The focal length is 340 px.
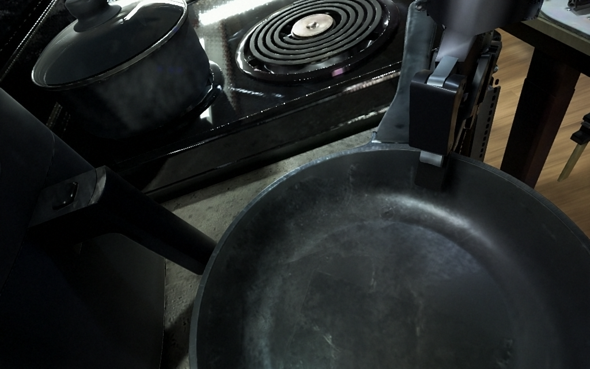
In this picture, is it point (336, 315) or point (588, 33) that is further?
point (588, 33)

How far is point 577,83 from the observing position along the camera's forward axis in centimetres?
147.9

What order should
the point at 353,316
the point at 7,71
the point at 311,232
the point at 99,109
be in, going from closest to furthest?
the point at 353,316, the point at 311,232, the point at 99,109, the point at 7,71

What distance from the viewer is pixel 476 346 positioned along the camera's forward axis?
0.239 m

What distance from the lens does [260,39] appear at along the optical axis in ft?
1.596

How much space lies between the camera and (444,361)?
9.39 inches

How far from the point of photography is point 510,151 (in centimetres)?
86.4

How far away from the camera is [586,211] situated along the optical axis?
1.131 meters

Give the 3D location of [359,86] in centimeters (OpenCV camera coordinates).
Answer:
(6.9, -10.6, 36.7)

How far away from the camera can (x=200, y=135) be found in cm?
38.2

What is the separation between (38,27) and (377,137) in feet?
1.854

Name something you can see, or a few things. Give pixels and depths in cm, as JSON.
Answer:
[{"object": "grey pot", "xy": [185, 60], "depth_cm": 38.8}]

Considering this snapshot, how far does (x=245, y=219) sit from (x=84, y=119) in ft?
0.776

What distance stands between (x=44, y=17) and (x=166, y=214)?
1.726 feet

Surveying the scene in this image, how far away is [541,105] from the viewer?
70.5 centimetres

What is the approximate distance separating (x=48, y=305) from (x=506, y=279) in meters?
0.312

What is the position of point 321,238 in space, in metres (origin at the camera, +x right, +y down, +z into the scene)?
(0.026, 0.051, 0.325)

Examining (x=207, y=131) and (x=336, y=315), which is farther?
(x=207, y=131)
